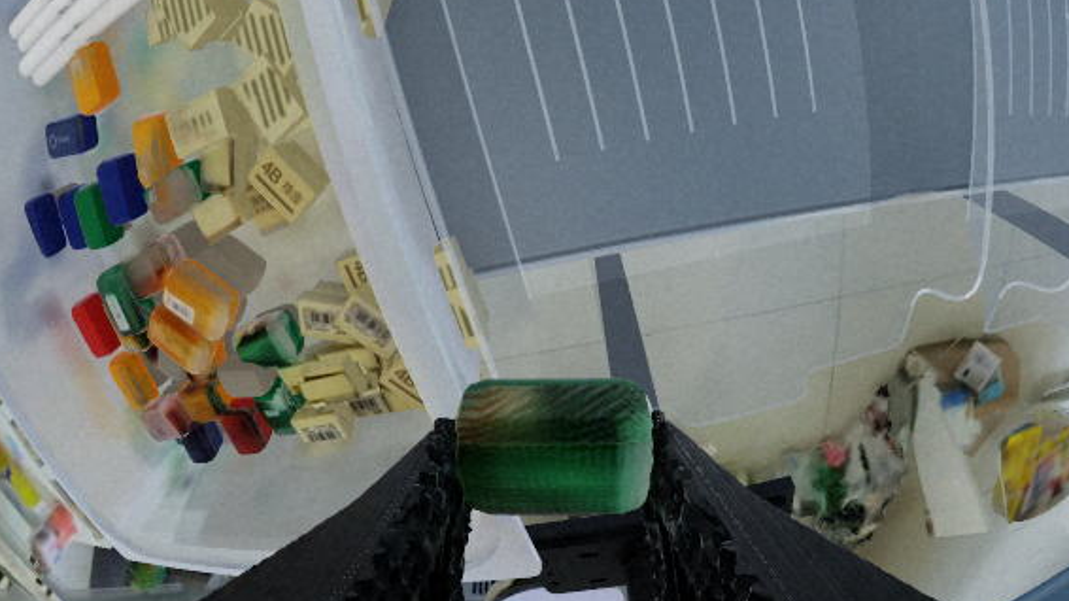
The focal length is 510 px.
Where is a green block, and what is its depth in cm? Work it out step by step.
Location: (510, 437)
Opposite edges: (455, 446), (653, 446)
Span in the image = 653 − 455 = 198 px
Actual span ≈ 3.4 cm
Distance = focal length × actual span ÷ span in the image = 510 × 3.4 ÷ 198 = 8.8 cm
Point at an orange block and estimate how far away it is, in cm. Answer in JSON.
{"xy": [104, 84], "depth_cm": 16.1}
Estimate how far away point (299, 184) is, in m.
0.191
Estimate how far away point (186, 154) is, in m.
0.162
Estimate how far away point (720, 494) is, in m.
0.062
